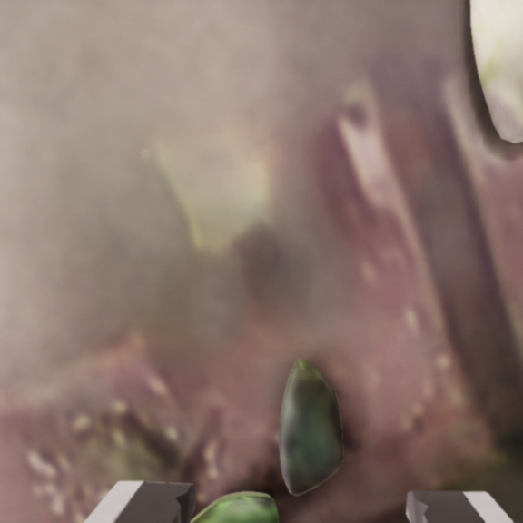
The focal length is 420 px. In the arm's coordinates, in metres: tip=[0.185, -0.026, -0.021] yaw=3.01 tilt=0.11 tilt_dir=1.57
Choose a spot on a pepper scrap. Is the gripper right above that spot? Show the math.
Pepper scrap: pixel (307, 428)
Going straight down, the gripper lands at: (295, 395)
Gap right in the picture ≈ 0.004 m
Gap up in the picture ≈ -0.012 m
Picture right, in the arm's axes = (cos(yaw), sin(yaw)) = (cos(3.01), sin(3.01)) = (-0.991, 0.131)
Picture up, in the arm's axes = (-sin(yaw), cos(yaw)) = (-0.131, -0.991)
Move = gap right × picture right + gap up × picture up = 0.004 × (-0.991, 0.131) + (-0.012) × (-0.131, -0.991) = (-0.002, 0.012) m
Target = tip + move = (0.185, -0.026) + (-0.002, 0.012) = (0.183, -0.014) m
Distance to move = √((-0.002)² + 0.012²) = 0.012 m
Lined up (within 0.02 m)? 0.012 < 0.02, so yes
